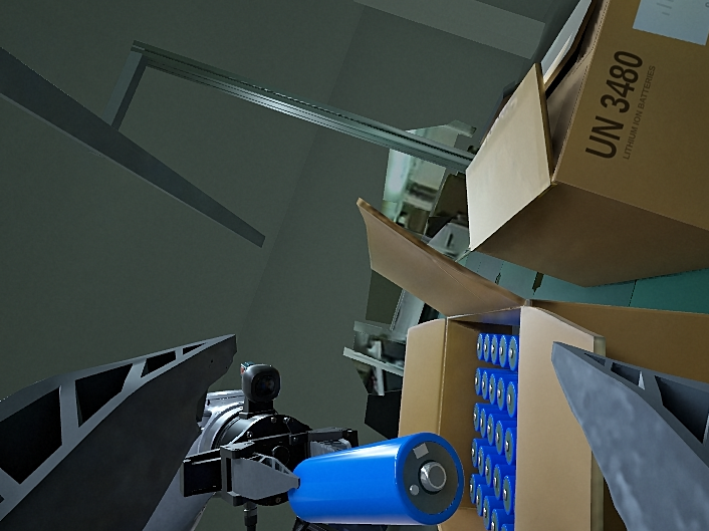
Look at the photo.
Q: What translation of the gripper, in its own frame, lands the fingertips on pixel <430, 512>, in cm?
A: In the gripper's own frame, the offset from the fingertips to pixel <430, 512> is 1.5 centimetres to the right, 12.6 centimetres down and 8.6 centimetres forward.
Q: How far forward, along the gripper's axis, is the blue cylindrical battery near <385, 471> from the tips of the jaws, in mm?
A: About 95 millimetres, forward only.
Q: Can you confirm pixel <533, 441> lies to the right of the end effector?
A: Yep
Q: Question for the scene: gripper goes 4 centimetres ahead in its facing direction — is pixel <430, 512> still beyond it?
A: Yep
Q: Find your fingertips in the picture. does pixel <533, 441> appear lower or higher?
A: Pixel <533, 441> is lower in the picture.
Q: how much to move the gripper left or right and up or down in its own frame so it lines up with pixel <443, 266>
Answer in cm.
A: The alignment correction needed for pixel <443, 266> in gripper coordinates is 3.2 centimetres to the right and 7.1 centimetres down.
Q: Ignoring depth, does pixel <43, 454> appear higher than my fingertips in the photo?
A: Nope.
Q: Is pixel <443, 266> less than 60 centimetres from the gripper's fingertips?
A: Yep
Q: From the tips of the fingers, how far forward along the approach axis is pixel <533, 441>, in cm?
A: 15.6 centimetres.
